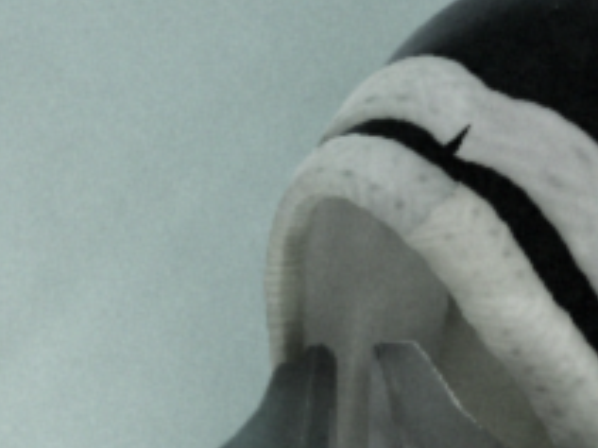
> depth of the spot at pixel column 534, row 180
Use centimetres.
Somewhere near 16.5 cm.
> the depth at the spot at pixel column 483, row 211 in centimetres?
It's roughly 16.5 cm from the lens.
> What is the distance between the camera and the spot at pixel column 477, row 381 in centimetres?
The depth is 22.9 cm.
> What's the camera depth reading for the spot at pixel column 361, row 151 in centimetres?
16.7 cm.
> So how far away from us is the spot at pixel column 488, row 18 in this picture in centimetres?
Approximately 17.4 cm.
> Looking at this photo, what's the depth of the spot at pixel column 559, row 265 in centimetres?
It's roughly 16.8 cm from the lens.
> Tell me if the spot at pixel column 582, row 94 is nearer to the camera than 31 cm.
Yes.
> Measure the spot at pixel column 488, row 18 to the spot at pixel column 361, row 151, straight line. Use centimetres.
It comes to 2.1 cm.
